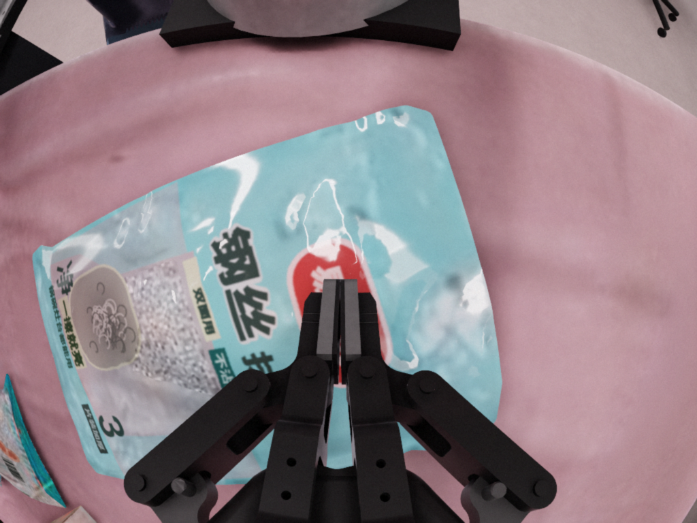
Input: Could you check which is nearer to the camera, the spot at pixel (514, 460) or the spot at pixel (248, 300)?
Output: spot at pixel (514, 460)
Input: Is the gap between the camera and the spot at pixel (417, 435) smaller than 70 millimetres? (Y/N)
Output: N
Input: Check whether the distance from the camera to the spot at pixel (231, 150) exceeds 94 millimetres. (Y/N)
Output: Y
Input: Does the gap between the lens and the spot at pixel (77, 143) exceed 370 millimetres? (Y/N)
Output: N
Input: Camera-to-spot at pixel (661, 323) range? Give it in mm.
Output: 144
Input: Depth to the spot at pixel (408, 231), please. Give it in mm.
Output: 141
Input: how far away is the spot at pixel (77, 143) from the spot at pixel (408, 231)
Give it in mm.
Output: 222
Input: Now find how far the spot at pixel (417, 435) is from the spot at pixel (248, 300). Give it in mm.
Output: 92
